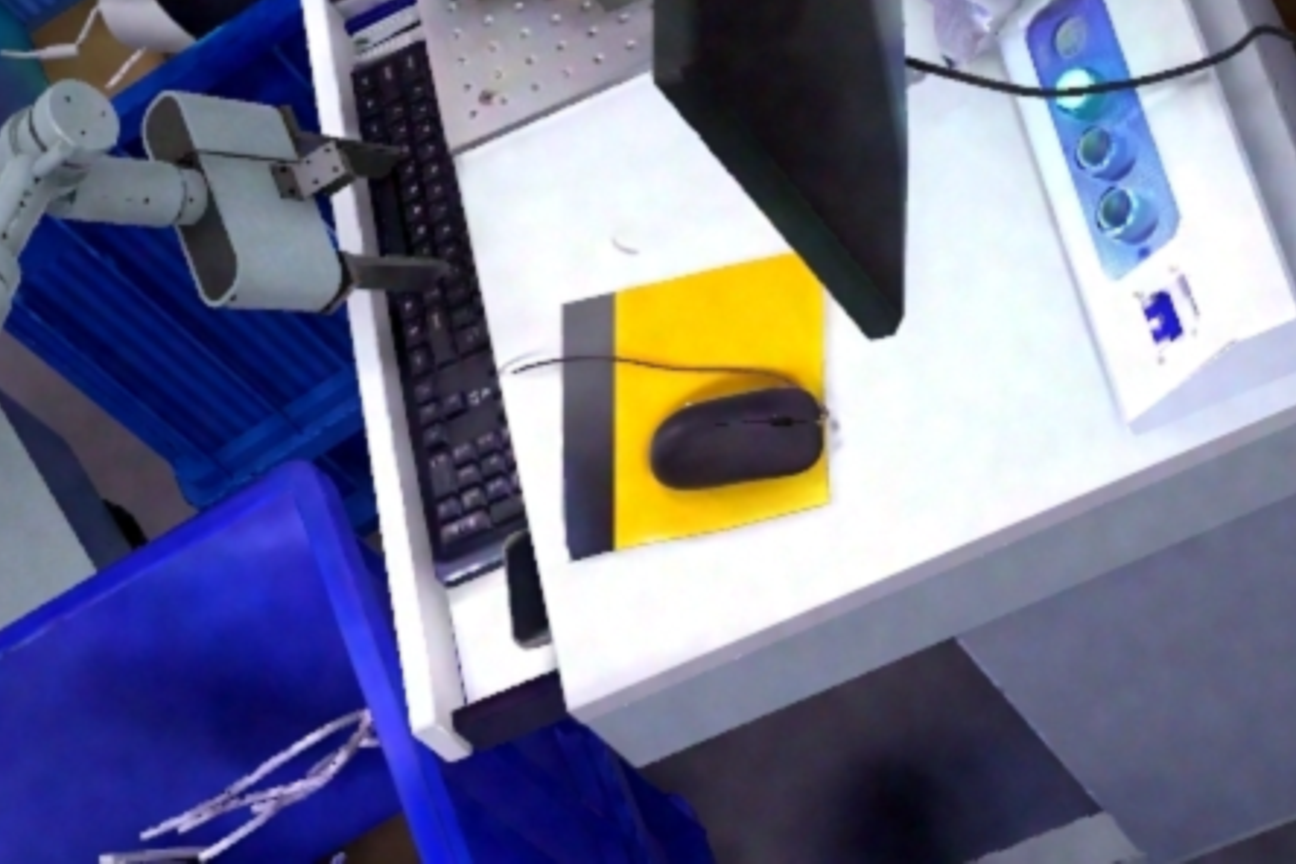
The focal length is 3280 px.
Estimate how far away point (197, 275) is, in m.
2.13
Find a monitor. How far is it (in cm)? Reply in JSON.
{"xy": [789, 103], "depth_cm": 172.5}
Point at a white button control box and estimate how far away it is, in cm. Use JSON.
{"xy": [1204, 305], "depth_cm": 197.6}
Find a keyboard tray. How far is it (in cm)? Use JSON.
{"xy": [518, 696], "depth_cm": 213.1}
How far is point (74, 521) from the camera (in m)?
2.87
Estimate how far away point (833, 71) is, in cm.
176.1
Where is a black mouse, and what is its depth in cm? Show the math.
Location: (769, 442)
Edges: (648, 452), (822, 425)
Size in the image = sqrt((822 - 648)^2 + (452 - 425)^2) = 176 px
True size ≈ 11.3 cm
Distance = focal length * true size / size in the image = 3280 * 11.3 / 176 = 210.6 cm
